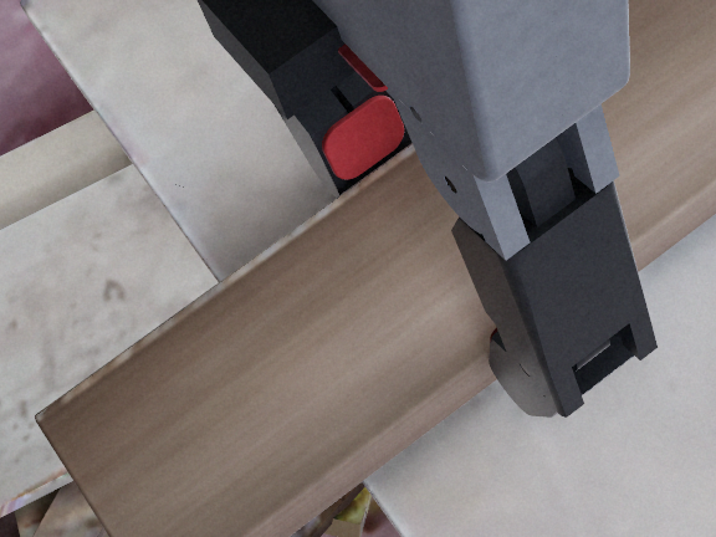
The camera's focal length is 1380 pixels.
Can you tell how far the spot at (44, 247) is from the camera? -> around 1419 mm
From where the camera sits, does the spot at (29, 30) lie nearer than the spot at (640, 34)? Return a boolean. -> false
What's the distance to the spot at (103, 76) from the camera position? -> around 641 mm
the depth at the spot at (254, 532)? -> around 495 mm
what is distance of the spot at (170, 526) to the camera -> around 501 mm
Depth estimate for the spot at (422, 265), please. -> around 531 mm
